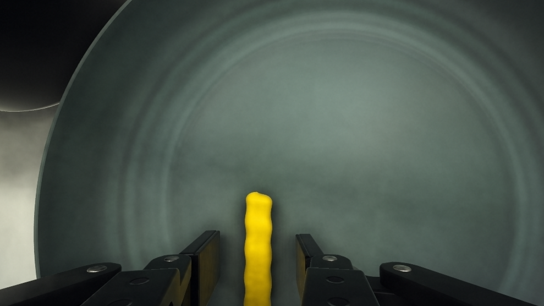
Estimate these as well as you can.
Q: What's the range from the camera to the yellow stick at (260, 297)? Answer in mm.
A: 111mm
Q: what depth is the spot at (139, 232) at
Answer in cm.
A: 12.2cm
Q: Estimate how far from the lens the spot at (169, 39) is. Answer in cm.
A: 12.3cm
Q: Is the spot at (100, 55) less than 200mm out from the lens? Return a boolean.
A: true
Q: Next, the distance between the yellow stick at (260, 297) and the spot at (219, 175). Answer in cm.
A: 5.9cm
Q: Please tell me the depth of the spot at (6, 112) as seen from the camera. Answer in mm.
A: 139mm
